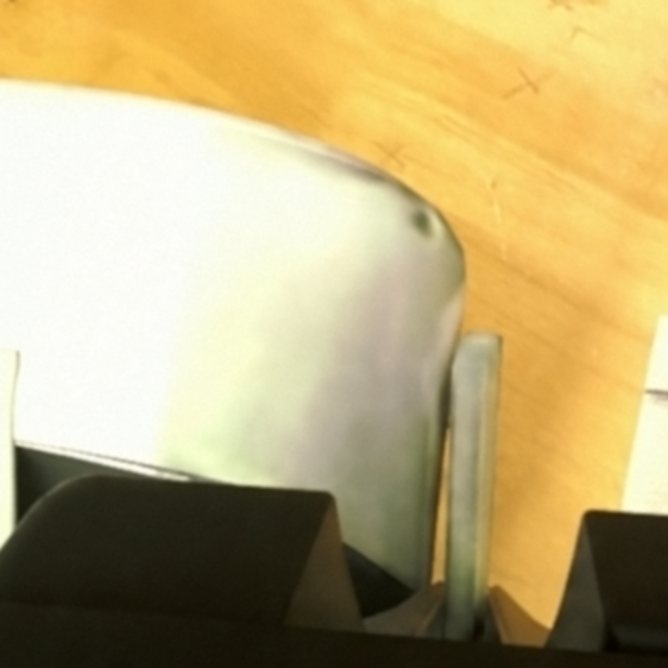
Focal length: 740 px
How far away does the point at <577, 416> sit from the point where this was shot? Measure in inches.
Estimated at 11.0 in.

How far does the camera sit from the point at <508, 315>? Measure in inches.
Estimated at 11.4 in.

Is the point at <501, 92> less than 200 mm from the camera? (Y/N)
N.

